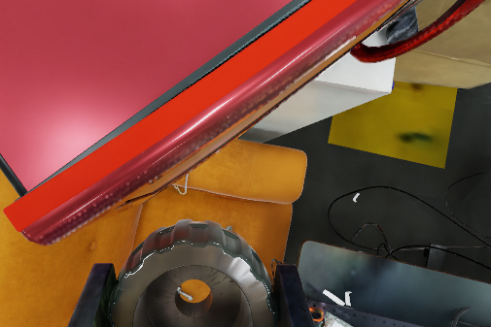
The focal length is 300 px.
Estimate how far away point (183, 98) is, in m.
0.156
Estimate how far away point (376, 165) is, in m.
1.516
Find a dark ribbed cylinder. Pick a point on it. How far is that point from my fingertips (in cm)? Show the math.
Where the fingertips would meet: pixel (194, 271), depth ≈ 12.0 cm
Dark ribbed cylinder: pixel (205, 252), depth ≈ 10.0 cm
Ahead = object depth - fingertip depth = 10.0 - 12.0 = -2.0 cm
Right of the fingertips ≈ 0.5 cm
Down from the fingertips ≈ -1.4 cm
Straight-line distance = √(ahead² + right² + down²) = √((-2.0)² + 0.5² + (-1.4)²) = 2.5 cm
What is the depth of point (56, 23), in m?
0.163
